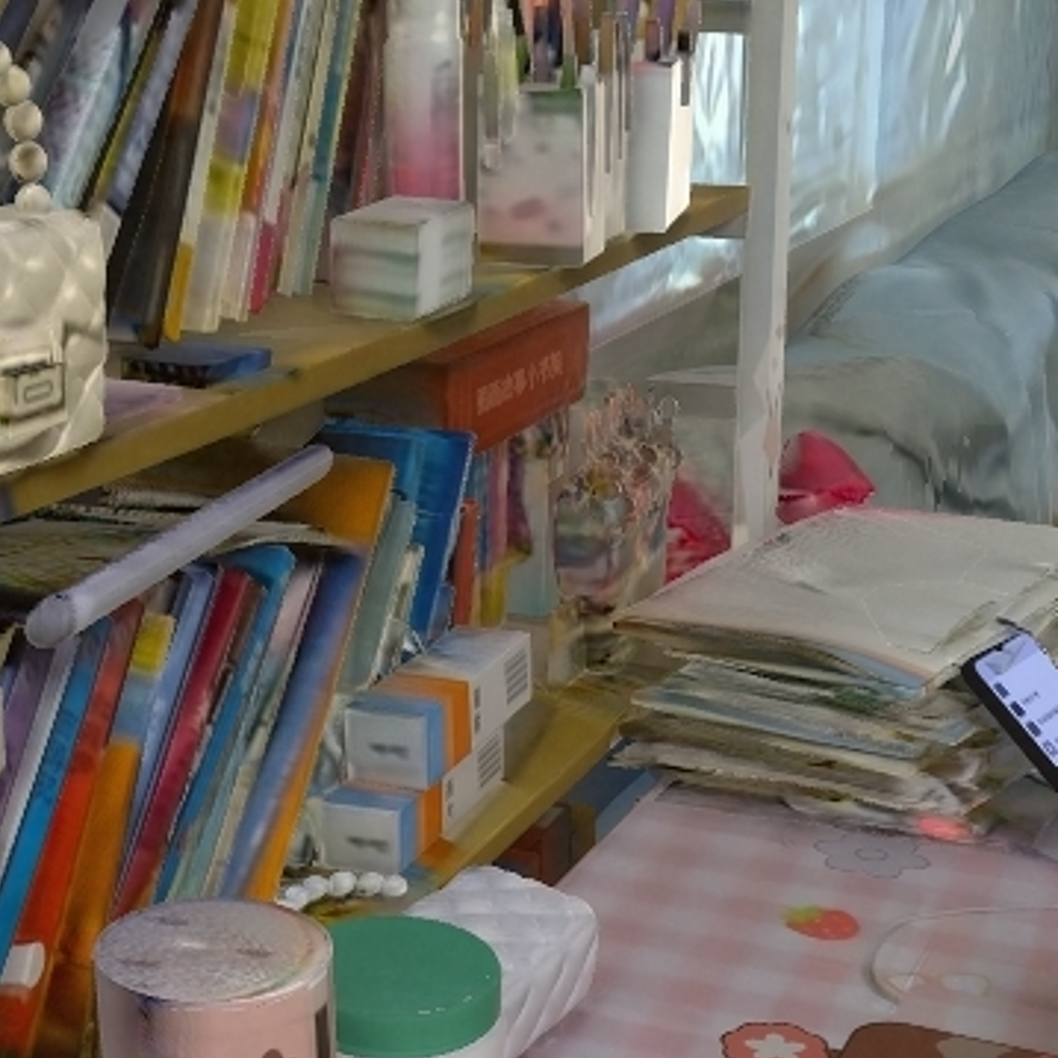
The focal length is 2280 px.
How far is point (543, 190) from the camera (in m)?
1.149
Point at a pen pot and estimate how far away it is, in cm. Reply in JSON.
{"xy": [614, 122], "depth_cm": 121.1}
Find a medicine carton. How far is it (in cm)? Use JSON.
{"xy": [411, 708], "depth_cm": 114.4}
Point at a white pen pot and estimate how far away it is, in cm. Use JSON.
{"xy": [646, 178], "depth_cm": 124.7}
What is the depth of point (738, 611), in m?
1.295
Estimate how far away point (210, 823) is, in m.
1.084
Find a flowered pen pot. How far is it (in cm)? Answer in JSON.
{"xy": [564, 166], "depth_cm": 114.4}
